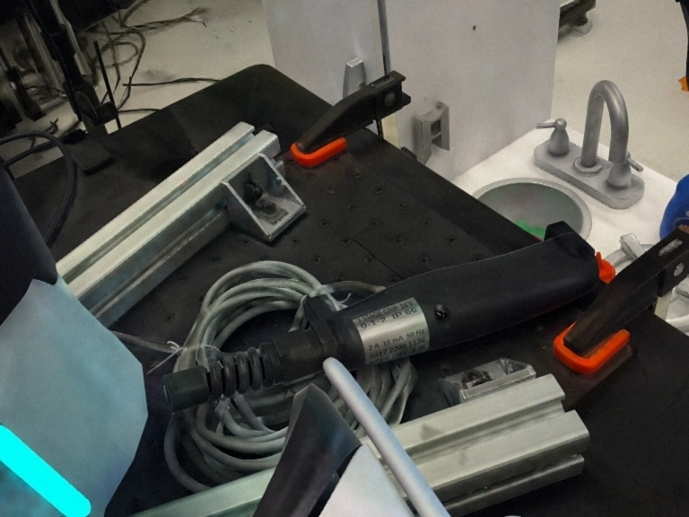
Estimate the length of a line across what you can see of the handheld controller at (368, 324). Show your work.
Physical size ≈ 25.7 cm
Endpoints: (162, 388), (595, 255)
Size in pixels = √((595 − 162)² + (388 − 255)²) = 453 px
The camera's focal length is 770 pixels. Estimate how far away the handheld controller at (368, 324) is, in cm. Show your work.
Depth = focal length × physical size / size in pixels = 770 × 25.7 / 453 = 43.7 cm
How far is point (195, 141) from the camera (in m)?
0.65
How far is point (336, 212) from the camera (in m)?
0.55
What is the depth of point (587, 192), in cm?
100.2
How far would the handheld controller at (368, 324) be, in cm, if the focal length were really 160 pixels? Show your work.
Depth = focal length × physical size / size in pixels = 160 × 25.7 / 453 = 9.1 cm
